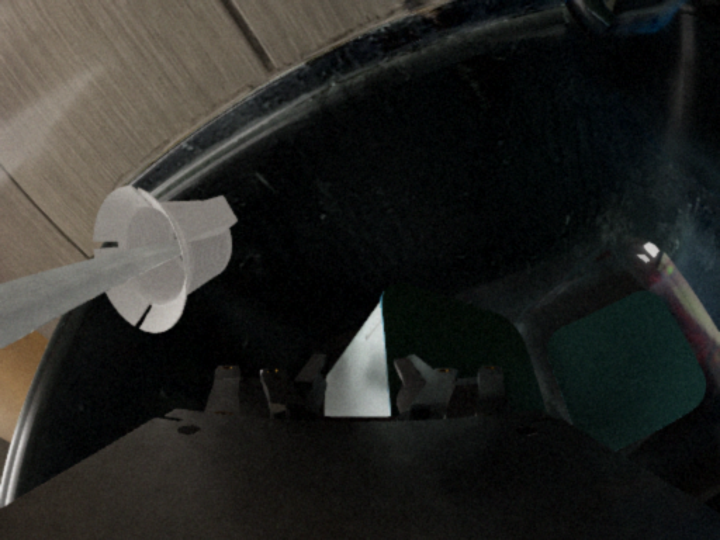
Exercise: find the lateral displacement from the fingertips to the spot at pixel (x=267, y=265). Use m.
0.084 metres left
In the approach direction, what's the distance between the fingertips and the spot at pixel (x=267, y=265)? Use m.
Approx. 0.117 metres
What's the distance from the claw tips to the spot at pixel (x=336, y=414)? Use m.
Approx. 0.057 metres
Is the spot at pixel (x=206, y=146) less than 0.09 metres away from the gripper tips or not?
No
